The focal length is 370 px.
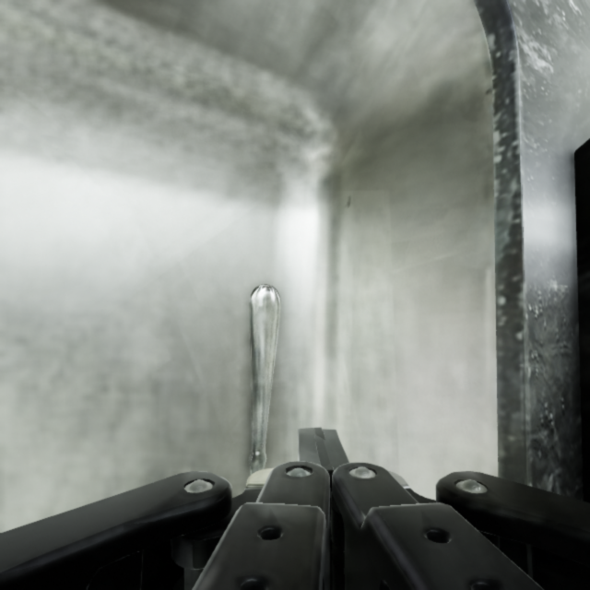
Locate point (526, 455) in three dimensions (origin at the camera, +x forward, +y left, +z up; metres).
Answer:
(0.138, -0.087, -0.060)

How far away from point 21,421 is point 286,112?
0.760ft

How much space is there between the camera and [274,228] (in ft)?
0.827

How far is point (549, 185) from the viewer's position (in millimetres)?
158

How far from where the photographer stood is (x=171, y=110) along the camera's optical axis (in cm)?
21.7

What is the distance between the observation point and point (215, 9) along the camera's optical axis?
0.588 ft

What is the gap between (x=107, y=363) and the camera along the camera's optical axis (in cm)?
19.7

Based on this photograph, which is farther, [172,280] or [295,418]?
[295,418]

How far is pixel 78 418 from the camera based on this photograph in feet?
0.622

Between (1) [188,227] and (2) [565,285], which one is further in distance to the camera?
(1) [188,227]

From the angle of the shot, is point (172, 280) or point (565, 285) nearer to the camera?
point (565, 285)

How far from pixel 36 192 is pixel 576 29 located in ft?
0.914

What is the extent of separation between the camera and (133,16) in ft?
0.599

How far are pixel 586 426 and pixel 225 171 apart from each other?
0.752 ft

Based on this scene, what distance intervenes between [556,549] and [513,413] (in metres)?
0.103

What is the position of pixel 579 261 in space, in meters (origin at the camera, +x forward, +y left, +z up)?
(0.164, -0.126, 0.015)

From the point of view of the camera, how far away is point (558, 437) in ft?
0.492

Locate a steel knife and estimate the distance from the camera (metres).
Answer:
(262, 303), 0.239 metres
